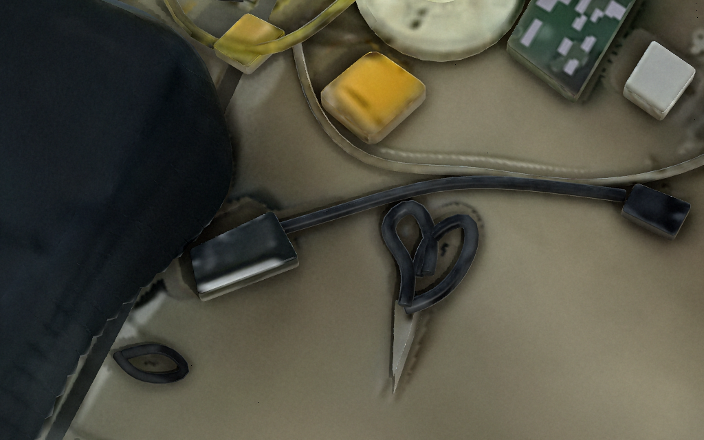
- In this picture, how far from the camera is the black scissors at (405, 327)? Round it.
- 1.7 m, roughly.
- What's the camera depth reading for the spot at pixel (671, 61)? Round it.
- Looks like 1.7 m.
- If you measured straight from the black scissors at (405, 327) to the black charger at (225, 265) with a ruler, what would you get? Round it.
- Roughly 0.1 m in a straight line.
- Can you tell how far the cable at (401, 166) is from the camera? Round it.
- It's 1.7 m away.
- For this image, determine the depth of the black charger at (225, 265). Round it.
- The camera is 1.6 m from the black charger at (225, 265).
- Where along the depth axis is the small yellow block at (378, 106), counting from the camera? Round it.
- Depth: 1.7 m.
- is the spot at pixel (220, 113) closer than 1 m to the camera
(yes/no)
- No
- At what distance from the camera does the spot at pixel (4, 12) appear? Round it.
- Estimated at 1.7 m.
